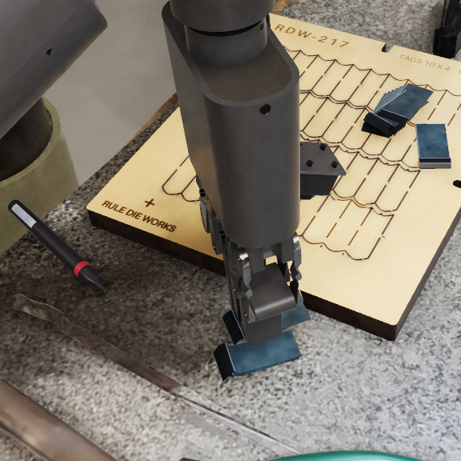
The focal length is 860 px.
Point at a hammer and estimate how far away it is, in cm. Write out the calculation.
Position in the image: (5, 409)
Edge pixels: (28, 448), (53, 413)
Size in the image = sqrt((53 - 28)^2 + (448 - 413)^2) = 43 px
Physical size ≈ 2.5 cm
Depth = focal length * physical size / size in the image = 860 * 2.5 / 43 = 50.0 cm
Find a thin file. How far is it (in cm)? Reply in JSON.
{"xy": [16, 304], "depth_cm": 60.2}
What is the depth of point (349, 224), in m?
0.623
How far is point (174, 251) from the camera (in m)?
0.630
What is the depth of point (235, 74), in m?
0.381
